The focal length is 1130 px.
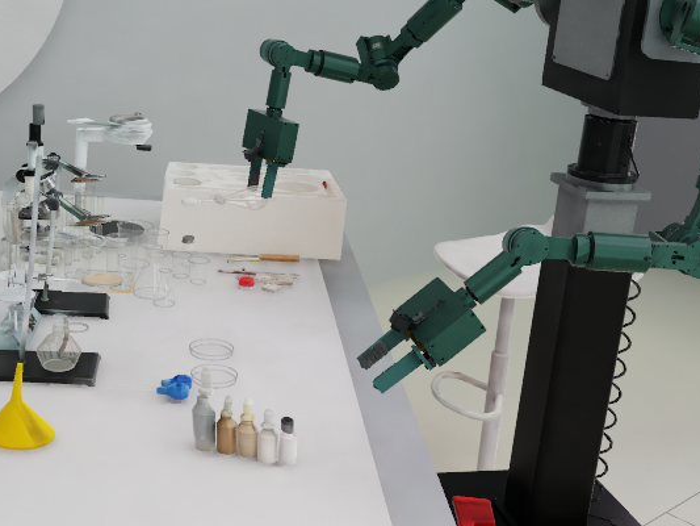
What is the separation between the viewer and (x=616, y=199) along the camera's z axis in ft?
7.09

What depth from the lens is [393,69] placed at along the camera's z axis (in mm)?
2599

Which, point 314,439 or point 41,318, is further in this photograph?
point 41,318

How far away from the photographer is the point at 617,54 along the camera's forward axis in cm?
200.9

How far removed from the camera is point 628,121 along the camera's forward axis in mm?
2156

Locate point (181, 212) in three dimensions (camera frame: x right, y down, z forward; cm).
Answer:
(-40.9, -12.3, 275.2)

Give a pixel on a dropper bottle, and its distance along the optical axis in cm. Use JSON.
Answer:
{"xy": [200, 410], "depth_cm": 176.6}

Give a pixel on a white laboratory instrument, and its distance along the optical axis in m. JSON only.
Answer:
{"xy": [120, 126], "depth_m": 2.688}

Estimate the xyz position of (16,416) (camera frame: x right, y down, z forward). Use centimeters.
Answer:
(-51.6, 23.6, 174.2)

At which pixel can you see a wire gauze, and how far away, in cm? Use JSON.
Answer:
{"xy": [118, 280], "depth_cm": 203.1}

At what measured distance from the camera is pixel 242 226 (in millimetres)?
2782

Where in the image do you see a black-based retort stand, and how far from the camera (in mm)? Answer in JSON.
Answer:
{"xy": [8, 359], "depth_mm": 2027}

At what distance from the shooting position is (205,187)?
2.78 m

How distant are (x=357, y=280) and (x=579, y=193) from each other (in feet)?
2.43

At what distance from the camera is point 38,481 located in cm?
165.3

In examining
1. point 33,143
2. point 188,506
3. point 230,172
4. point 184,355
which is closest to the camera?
point 188,506

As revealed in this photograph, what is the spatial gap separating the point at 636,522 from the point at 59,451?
1.33 m

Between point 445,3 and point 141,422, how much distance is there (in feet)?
3.86

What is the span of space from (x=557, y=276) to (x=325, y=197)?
0.75m

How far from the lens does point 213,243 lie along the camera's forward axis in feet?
9.14

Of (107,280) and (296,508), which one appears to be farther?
(107,280)

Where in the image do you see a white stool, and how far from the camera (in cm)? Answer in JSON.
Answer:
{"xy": [495, 378], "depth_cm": 311.0}

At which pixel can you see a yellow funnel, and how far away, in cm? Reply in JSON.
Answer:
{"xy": [16, 425], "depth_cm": 173.9}
